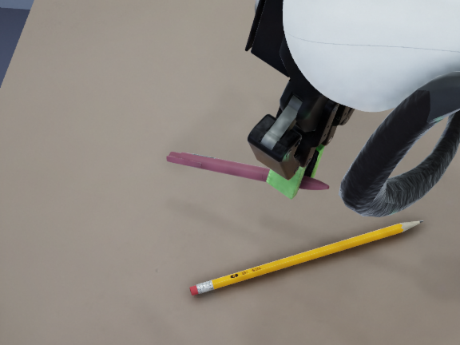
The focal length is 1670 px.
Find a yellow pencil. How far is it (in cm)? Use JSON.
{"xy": [235, 279], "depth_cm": 124.7}
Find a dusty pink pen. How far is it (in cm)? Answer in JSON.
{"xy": [180, 157], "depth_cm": 121.5}
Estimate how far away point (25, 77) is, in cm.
135.5
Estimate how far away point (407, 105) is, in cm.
80.5
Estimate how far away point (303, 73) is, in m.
0.882
